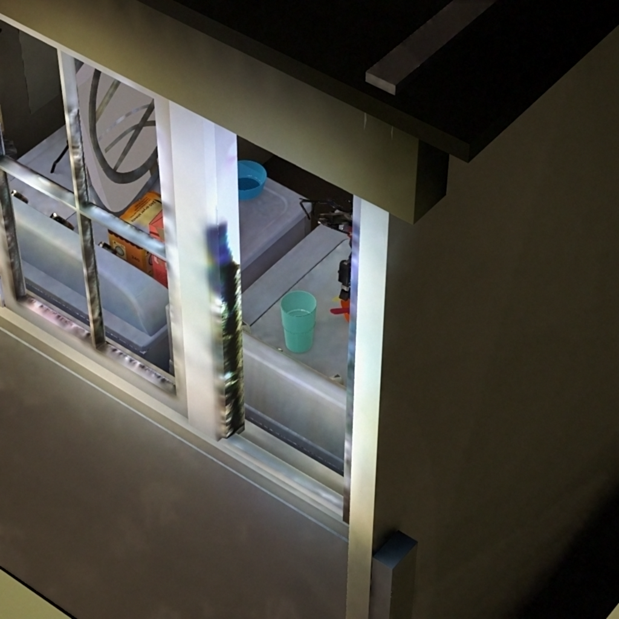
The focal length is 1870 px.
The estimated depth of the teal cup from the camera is 15 ft.
